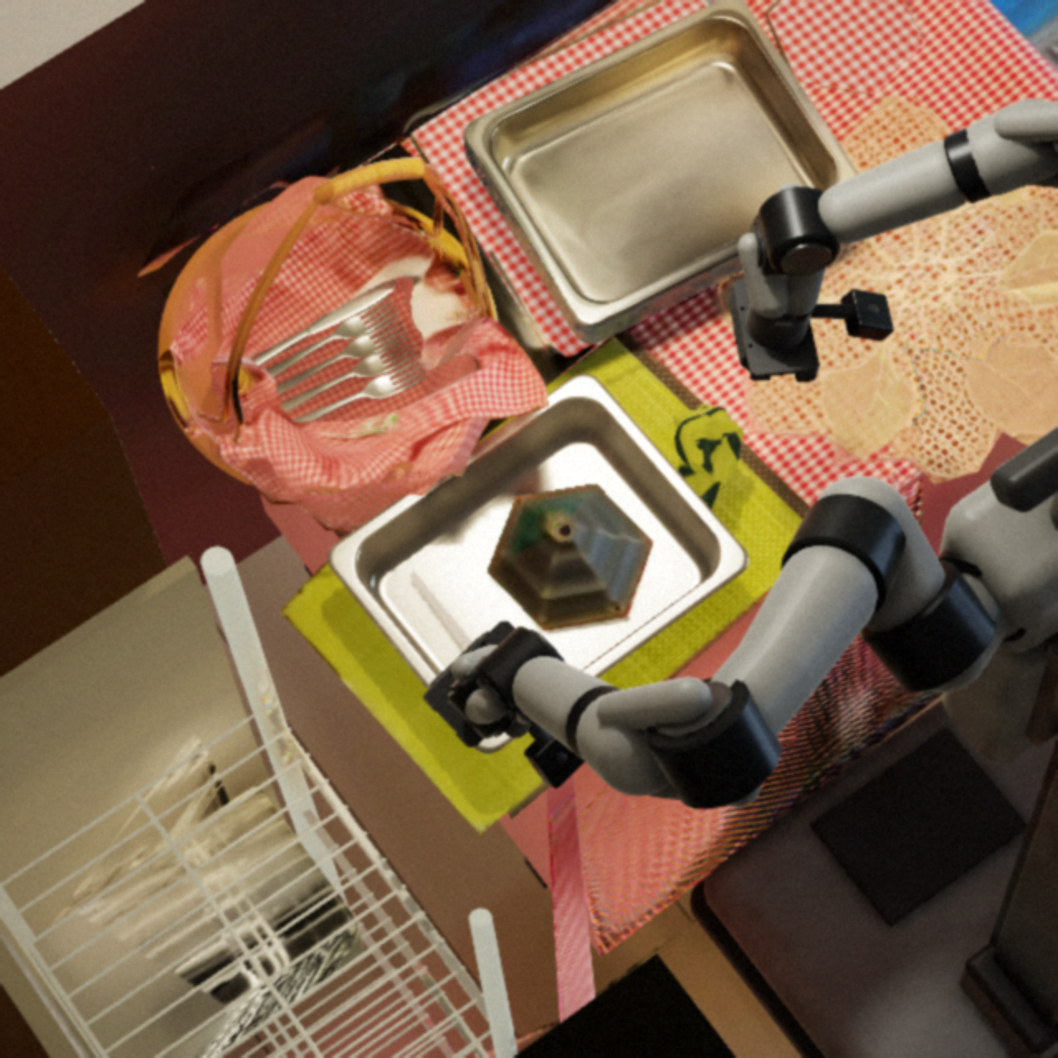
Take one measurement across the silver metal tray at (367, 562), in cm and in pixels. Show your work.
Actual size ≈ 32.2 cm
Edges: (403, 657), (669, 463)
Size in the image = √((669 - 403)² + (657 - 463)²) = 329 px
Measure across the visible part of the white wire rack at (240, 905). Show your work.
Actual size ≈ 35.2 cm
Edges: (67, 1014), (348, 811)
Size in the image = √((348 - 67)² + (1014 - 811)²) = 347 px
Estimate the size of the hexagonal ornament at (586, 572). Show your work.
Actual size ≈ 16.3 cm
Edges: (514, 500), (628, 614)
Size in the image = √((628 - 514)² + (614 - 500)²) = 161 px
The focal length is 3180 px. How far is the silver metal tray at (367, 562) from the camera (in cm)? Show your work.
Distance = focal length × actual size / size in the image = 3180 × 32.2 / 329 = 311.2 cm
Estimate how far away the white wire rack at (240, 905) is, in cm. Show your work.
Distance = focal length × actual size / size in the image = 3180 × 35.2 / 347 = 322.6 cm
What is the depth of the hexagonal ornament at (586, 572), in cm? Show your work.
Distance = focal length × actual size / size in the image = 3180 × 16.3 / 161 = 322.0 cm
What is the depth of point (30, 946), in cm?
295.6
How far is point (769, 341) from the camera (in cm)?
293.4
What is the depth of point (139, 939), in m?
3.119
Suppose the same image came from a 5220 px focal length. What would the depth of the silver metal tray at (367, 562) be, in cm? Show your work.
Distance = focal length × actual size / size in the image = 5220 × 32.2 / 329 = 510.9 cm
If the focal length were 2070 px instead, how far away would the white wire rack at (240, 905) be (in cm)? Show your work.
Distance = focal length × actual size / size in the image = 2070 × 35.2 / 347 = 210.0 cm
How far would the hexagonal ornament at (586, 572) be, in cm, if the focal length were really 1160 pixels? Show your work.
Distance = focal length × actual size / size in the image = 1160 × 16.3 / 161 = 117.4 cm
